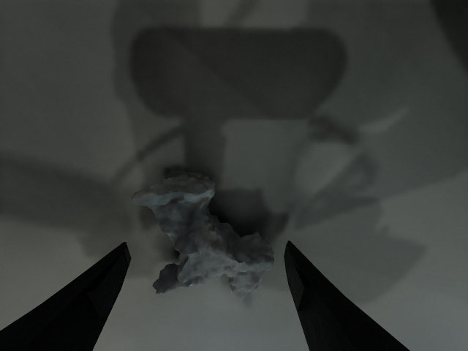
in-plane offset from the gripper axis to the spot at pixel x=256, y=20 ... Right: 0.023 meters; up: 0.103 meters.
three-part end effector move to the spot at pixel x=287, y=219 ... Right: 0.046 meters; up: 0.012 meters; forward: 0.009 meters.
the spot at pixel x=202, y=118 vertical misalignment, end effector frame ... Up: 0.069 meters.
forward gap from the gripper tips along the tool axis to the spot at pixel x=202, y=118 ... 0.010 meters.
